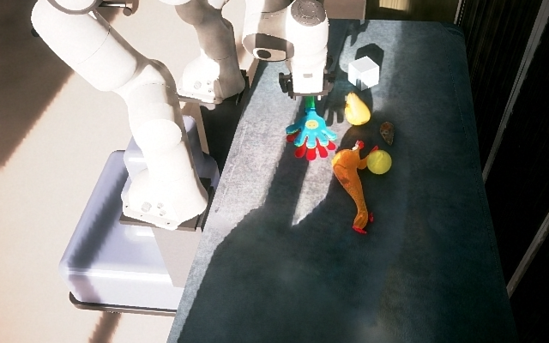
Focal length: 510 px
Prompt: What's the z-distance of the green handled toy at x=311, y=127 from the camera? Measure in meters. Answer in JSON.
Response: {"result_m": 1.31}

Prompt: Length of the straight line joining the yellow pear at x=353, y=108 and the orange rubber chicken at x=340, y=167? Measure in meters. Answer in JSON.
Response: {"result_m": 0.24}

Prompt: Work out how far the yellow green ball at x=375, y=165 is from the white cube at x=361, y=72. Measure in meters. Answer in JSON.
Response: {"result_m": 0.38}

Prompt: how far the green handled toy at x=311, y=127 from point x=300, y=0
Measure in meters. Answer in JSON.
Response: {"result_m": 0.38}

